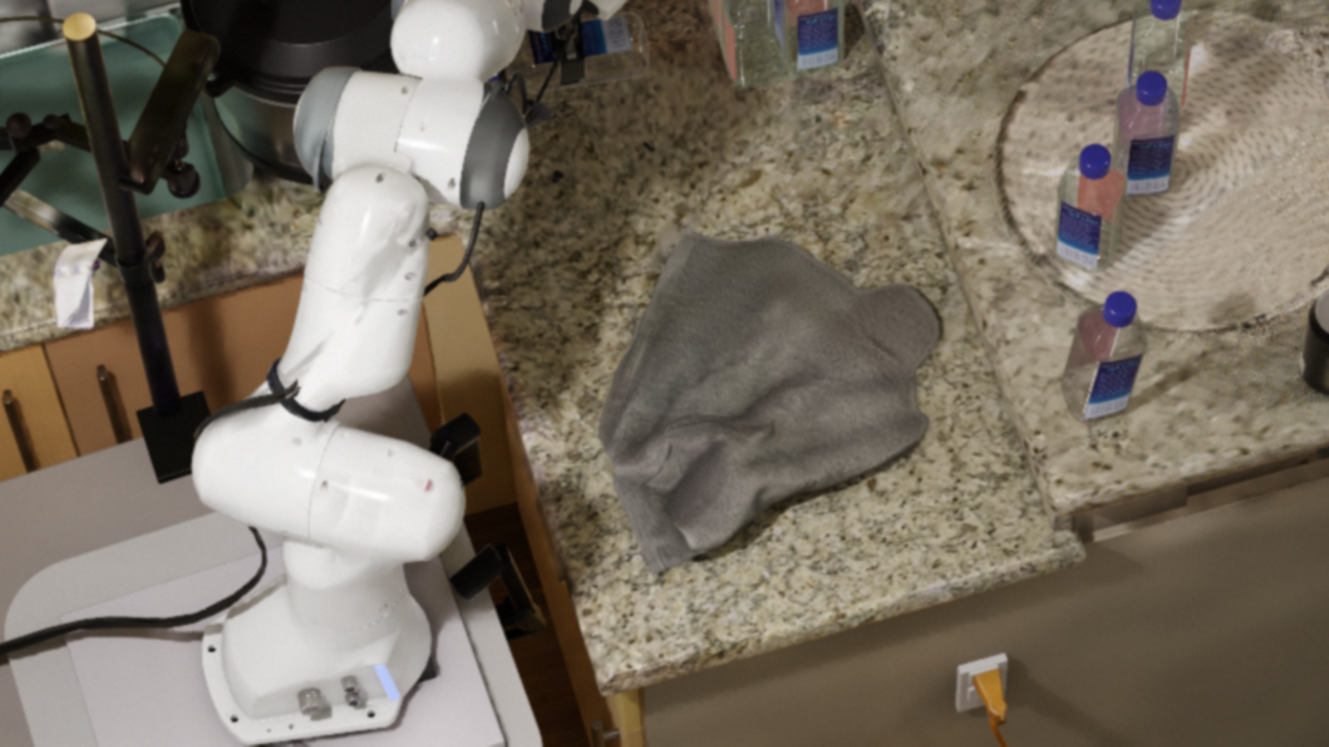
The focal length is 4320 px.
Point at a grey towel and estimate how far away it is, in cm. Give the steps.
Location: (729, 331)
Edge pixels: (600, 441), (909, 287)
Size in pixels = sqrt((909 - 600)^2 + (441 - 287)^2) = 345 px
True size: about 36.6 cm
Depth = focal length * true size / size in pixels = 4320 * 36.6 / 345 = 458.3 cm
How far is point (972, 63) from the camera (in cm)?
448.8
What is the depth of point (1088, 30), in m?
4.504
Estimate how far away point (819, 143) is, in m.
4.581
